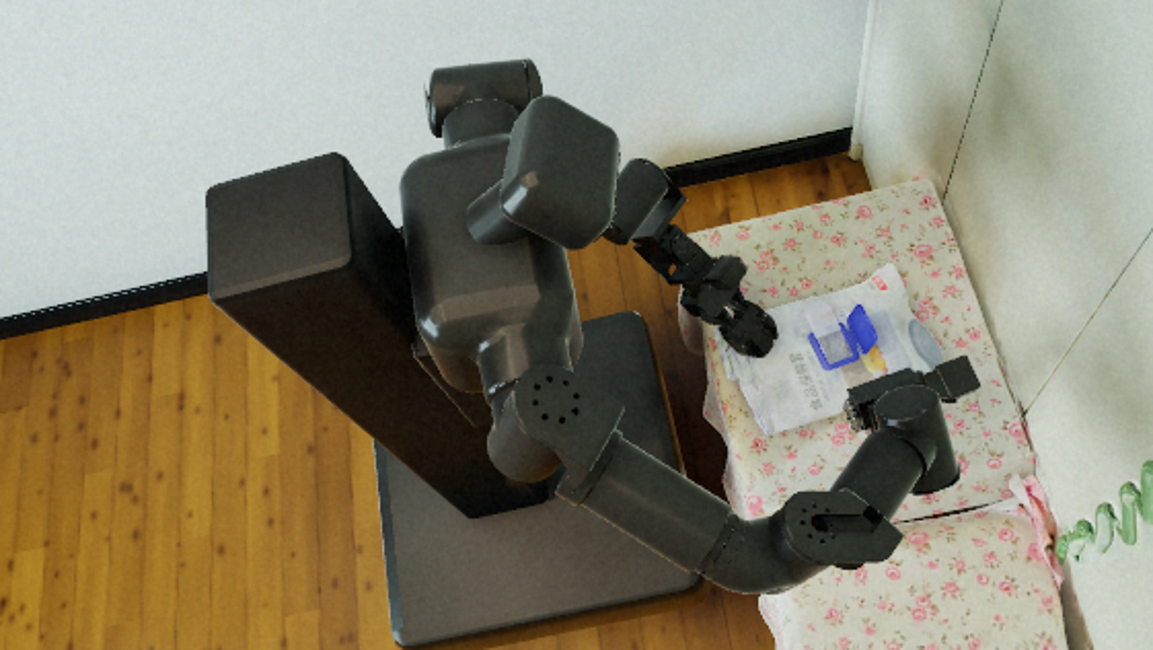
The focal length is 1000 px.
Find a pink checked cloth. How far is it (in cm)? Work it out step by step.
Position in the image: (1036, 492)
Edge pixels: (1030, 475), (1061, 582)
Apparent span = √((1061 - 1030)² + (582 - 475)²) = 111 px
Actual span ≈ 15.8 cm
Distance = focal length × actual span / apparent span = 1000 × 15.8 / 111 = 142.3 cm
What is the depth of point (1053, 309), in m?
1.338
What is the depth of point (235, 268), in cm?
103.4
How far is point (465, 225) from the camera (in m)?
1.111
